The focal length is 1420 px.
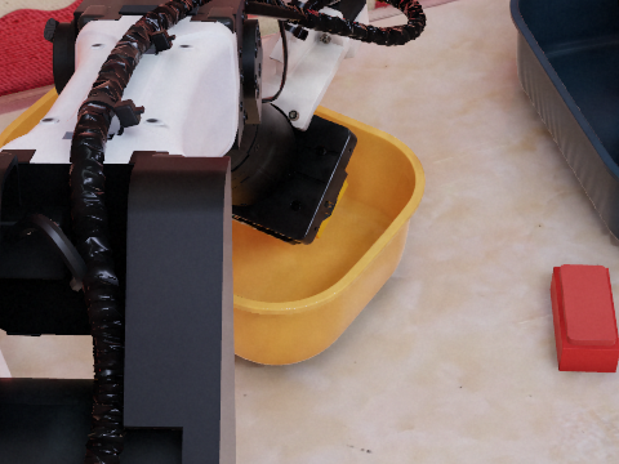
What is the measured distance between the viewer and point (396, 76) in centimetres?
100.1

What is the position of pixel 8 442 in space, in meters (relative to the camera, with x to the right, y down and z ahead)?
(-0.081, 0.057, 0.380)

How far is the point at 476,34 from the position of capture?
103.6cm

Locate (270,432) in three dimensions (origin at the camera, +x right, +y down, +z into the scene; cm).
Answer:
(-2.1, 10.9, 77.6)

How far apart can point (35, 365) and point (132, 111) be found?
419mm

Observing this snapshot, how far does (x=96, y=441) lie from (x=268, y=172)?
36.2 cm

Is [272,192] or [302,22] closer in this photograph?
[302,22]

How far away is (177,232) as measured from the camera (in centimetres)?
37.8

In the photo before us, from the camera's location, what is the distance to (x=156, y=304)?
0.38 m

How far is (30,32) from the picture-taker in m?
1.00

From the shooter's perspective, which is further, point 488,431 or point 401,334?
point 401,334

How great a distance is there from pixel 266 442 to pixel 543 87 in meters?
0.31

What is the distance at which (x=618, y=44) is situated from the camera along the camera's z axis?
40.10 inches

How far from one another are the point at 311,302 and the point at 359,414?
2.95 inches

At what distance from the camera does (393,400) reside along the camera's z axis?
79.2 centimetres

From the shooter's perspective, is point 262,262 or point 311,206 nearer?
point 311,206

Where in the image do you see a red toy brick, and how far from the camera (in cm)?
(586, 293), 81.6 cm

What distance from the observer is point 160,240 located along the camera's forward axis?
14.90 inches
